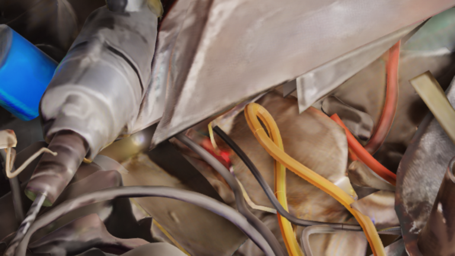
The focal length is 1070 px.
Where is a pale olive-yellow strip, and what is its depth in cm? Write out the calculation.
Position in the image: (439, 101)
Endpoints: (431, 112), (448, 100)
Size in the image = √((448 − 431)² + (112 − 100)²) = 21 px
Physical size ≈ 1.5 cm
Distance from the camera = focal length × physical size ÷ size in the image = 1070 × 1.5 ÷ 21 = 76.4 cm
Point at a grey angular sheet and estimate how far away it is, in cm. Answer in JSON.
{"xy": [352, 64], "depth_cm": 81.8}
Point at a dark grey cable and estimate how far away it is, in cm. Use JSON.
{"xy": [276, 248], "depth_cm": 71.0}
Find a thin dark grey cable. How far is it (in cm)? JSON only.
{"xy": [288, 216], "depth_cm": 74.8}
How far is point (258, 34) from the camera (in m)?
0.821
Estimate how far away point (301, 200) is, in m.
0.773
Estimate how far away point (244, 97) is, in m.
0.806
